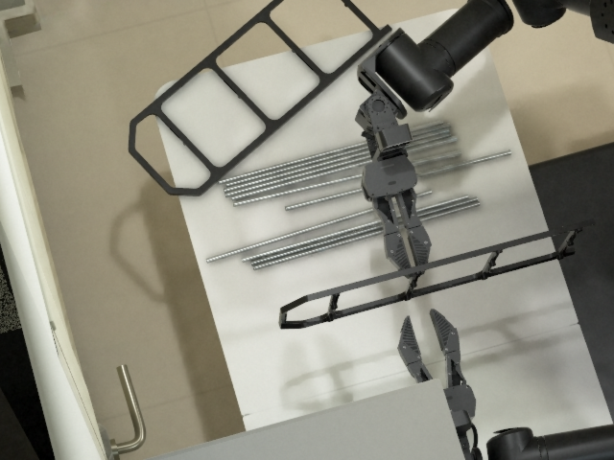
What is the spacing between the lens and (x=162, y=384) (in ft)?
12.45

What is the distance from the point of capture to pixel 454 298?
3228 millimetres

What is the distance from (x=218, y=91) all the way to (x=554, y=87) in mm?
975

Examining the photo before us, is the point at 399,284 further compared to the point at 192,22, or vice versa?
the point at 192,22

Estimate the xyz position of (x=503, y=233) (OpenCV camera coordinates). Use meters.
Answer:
(0.343, 0.006, 3.264)

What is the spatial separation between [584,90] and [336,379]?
1.14 m

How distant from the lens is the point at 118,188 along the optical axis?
3.90 metres

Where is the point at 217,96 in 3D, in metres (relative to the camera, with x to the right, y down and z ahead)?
(-0.159, -0.237, 3.313)

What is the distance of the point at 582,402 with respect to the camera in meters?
3.19

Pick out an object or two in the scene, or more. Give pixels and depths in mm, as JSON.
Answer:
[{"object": "silver metal rod", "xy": [264, 178], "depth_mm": 3265}]

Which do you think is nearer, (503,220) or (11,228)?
(11,228)

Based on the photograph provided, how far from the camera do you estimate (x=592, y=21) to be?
2.80 metres

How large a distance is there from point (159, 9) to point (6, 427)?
95.7 cm

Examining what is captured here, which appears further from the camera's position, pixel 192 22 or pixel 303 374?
pixel 192 22

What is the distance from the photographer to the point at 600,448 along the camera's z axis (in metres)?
2.89

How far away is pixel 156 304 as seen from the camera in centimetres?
384.0

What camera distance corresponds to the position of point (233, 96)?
3.31 meters

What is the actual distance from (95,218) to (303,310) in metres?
0.82
